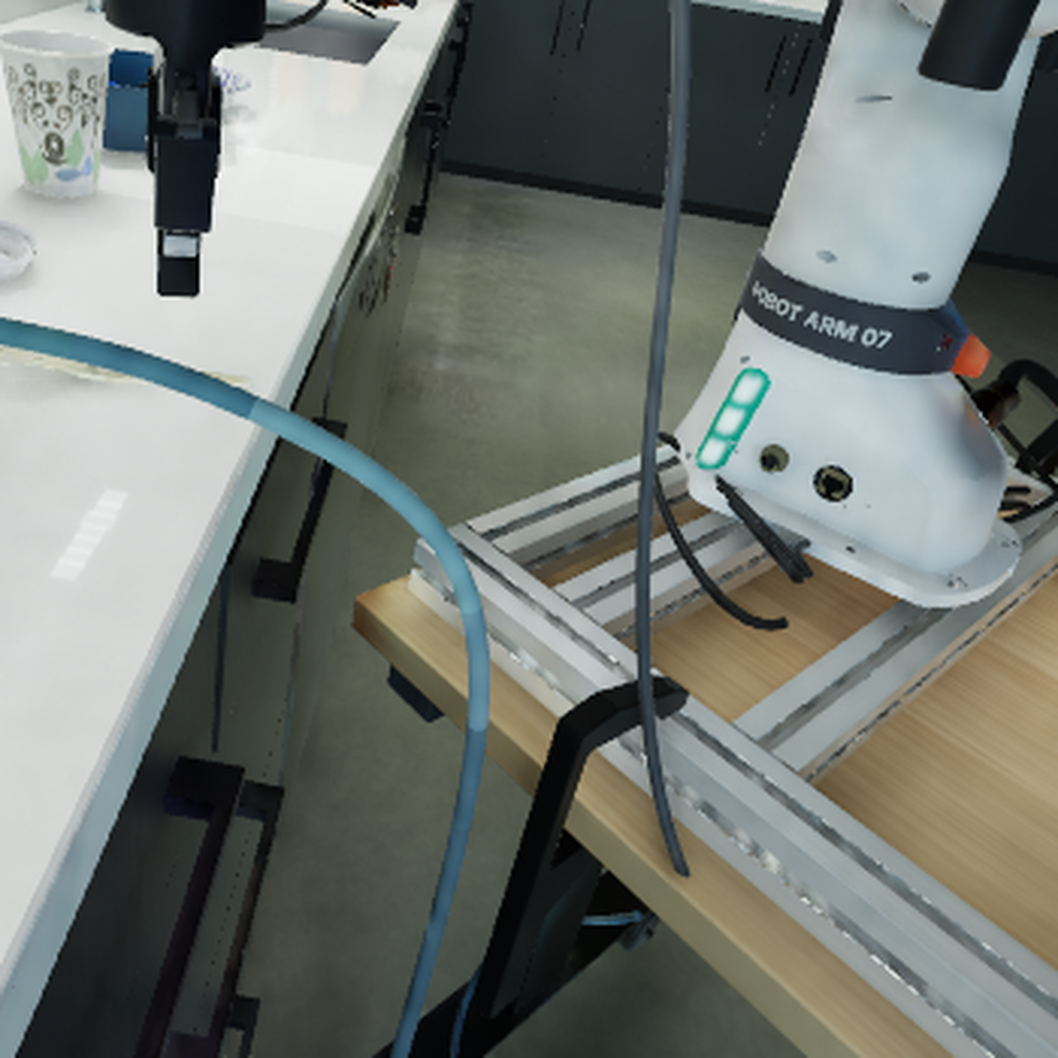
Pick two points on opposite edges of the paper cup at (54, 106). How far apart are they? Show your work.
True span ~ 13.6 cm
Edges: (54, 30), (54, 196)
Span in the image = 196 - 30 = 166 px
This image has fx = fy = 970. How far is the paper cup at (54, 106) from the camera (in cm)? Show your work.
Distance from the camera = focal length * true span / span in the image = 970 * 13.6 / 166 = 79.5 cm
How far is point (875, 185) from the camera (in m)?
0.530
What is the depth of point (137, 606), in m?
0.399
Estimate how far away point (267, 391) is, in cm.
56.9
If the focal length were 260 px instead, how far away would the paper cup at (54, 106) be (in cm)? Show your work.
Distance from the camera = focal length * true span / span in the image = 260 * 13.6 / 166 = 21.3 cm
